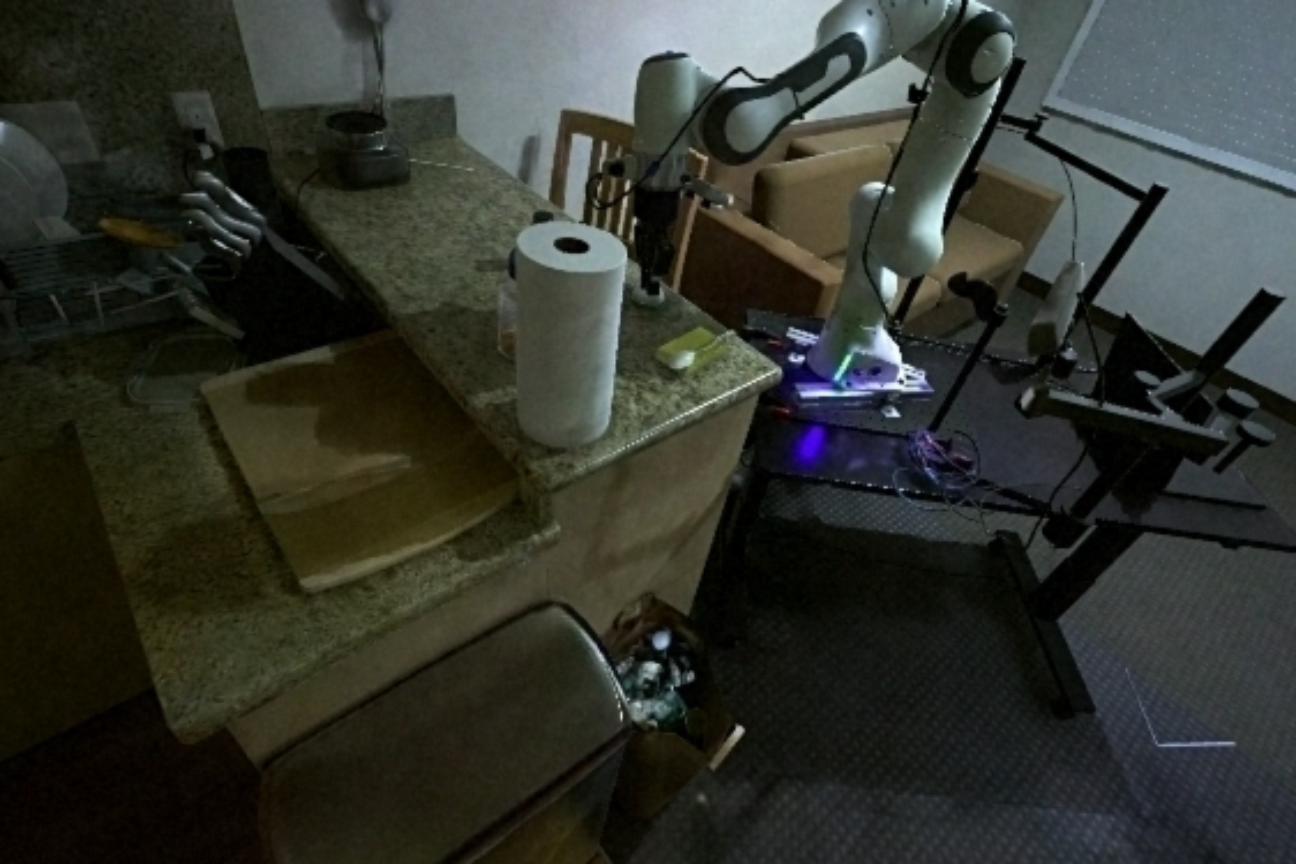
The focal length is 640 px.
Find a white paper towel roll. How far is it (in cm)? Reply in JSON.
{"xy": [586, 293], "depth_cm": 74.6}
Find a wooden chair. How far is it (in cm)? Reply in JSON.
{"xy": [570, 123], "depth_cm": 182.3}
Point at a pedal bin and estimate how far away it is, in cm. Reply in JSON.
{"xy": [503, 720], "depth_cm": 92.4}
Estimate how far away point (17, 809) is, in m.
1.296
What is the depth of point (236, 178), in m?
1.239
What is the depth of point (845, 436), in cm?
137.3
